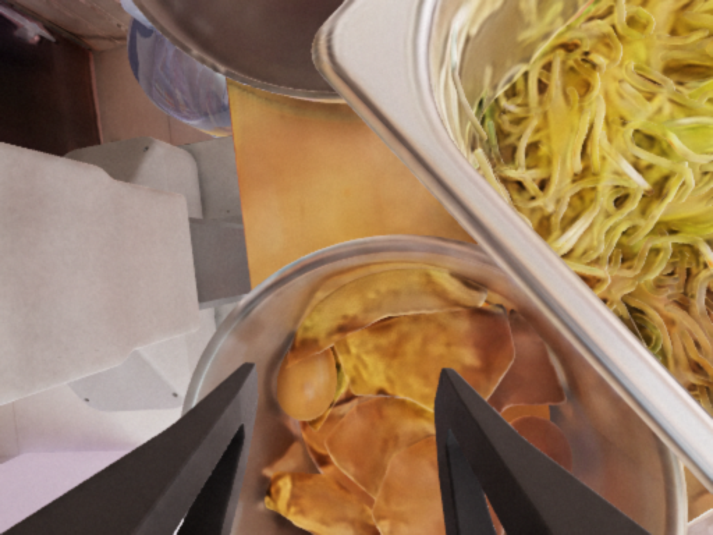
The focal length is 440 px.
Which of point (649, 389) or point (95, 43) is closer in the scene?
point (649, 389)

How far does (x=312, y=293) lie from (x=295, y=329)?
0.04 metres

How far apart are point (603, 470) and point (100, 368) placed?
0.38 meters

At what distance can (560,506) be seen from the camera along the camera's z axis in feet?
0.20

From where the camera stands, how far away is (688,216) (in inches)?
7.90

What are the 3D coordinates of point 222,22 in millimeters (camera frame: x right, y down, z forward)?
(-88, -159, 287)

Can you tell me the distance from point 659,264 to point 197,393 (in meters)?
0.22

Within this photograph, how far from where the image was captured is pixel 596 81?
0.20 metres

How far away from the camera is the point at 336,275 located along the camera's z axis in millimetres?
209

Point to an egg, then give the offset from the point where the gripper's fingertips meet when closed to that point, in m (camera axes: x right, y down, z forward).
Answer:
(295, 383), offset (-0.032, 0.036, 0.138)

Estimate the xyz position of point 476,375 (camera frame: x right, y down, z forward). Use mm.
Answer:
(63, 56, 230)

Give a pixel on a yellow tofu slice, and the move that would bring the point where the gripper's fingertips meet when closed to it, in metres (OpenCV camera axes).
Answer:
(371, 354), offset (0.011, 0.018, 0.129)

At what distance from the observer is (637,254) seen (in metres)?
0.22

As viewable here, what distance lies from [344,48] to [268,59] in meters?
0.18

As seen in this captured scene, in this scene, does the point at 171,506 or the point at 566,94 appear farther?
the point at 566,94

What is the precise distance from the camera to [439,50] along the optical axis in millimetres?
135

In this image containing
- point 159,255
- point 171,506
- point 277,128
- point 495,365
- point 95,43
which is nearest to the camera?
point 171,506

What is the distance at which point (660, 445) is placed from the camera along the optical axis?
0.15 metres

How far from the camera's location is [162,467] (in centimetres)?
6.7
